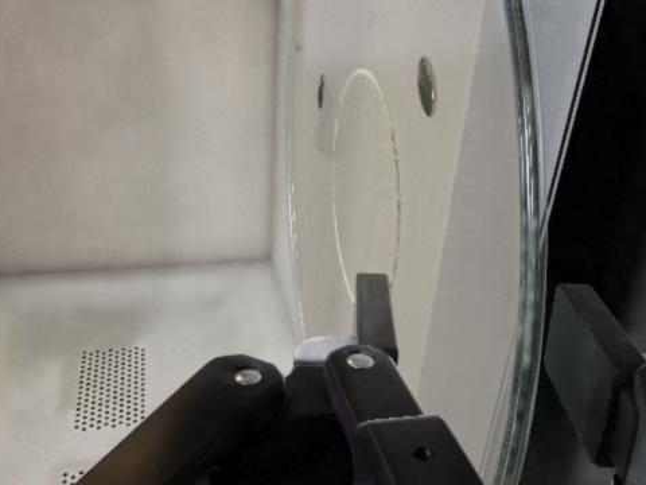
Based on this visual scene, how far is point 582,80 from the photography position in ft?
0.571

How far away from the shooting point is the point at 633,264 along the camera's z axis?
19.5cm

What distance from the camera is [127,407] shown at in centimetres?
40.0

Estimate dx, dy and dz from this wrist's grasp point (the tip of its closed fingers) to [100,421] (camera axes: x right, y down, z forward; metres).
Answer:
(-0.154, 0.080, 0.223)

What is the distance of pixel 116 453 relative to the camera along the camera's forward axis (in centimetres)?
9.5

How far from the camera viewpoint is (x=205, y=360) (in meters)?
0.438

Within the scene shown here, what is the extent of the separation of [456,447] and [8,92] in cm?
39.9

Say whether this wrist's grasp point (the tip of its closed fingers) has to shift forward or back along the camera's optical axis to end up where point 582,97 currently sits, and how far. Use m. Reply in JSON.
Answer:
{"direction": "forward", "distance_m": 0.047}

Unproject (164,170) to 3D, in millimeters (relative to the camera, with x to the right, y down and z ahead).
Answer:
(-102, -46, 464)

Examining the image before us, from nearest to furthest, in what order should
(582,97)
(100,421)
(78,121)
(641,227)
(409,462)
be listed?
(409,462), (641,227), (582,97), (100,421), (78,121)

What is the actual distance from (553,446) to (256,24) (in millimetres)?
295

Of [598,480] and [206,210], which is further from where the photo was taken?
[206,210]

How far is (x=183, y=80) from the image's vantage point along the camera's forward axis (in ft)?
1.431

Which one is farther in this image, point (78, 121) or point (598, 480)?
point (78, 121)

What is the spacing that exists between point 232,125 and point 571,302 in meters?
0.336

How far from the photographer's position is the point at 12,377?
41.3 centimetres

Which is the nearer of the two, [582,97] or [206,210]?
[582,97]

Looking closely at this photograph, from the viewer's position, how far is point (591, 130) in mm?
211

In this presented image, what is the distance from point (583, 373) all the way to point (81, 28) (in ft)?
1.172

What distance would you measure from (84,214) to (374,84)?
0.966ft

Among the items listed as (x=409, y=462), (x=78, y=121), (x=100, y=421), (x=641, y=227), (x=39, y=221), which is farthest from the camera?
(x=39, y=221)

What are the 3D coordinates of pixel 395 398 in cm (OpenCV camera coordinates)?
(1.1, 2.4, 11.0)

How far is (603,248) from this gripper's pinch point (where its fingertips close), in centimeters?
6.4

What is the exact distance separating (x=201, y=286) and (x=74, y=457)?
153 millimetres

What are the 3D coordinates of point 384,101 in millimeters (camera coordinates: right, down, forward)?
(19, -43, 223)

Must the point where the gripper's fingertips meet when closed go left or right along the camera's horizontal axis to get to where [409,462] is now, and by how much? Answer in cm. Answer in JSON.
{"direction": "left", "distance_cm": 2.2}

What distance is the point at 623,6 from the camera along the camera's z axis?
7.61 inches
